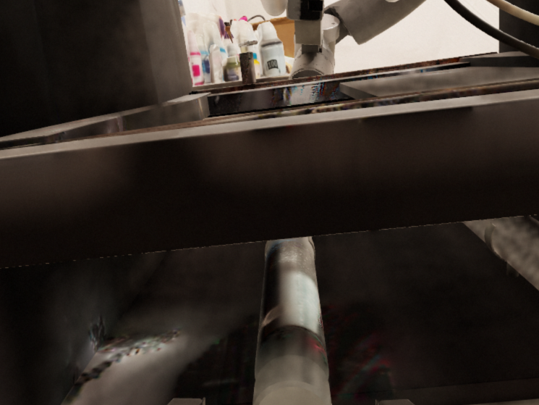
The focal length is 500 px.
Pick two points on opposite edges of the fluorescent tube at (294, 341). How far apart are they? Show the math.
True size ≈ 2.4 cm
Opposite edges: (257, 341), (324, 341)
Size in pixels = 324 − 257 = 67 px
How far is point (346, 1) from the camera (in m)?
0.704
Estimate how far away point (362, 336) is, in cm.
23.4
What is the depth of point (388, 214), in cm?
12.2
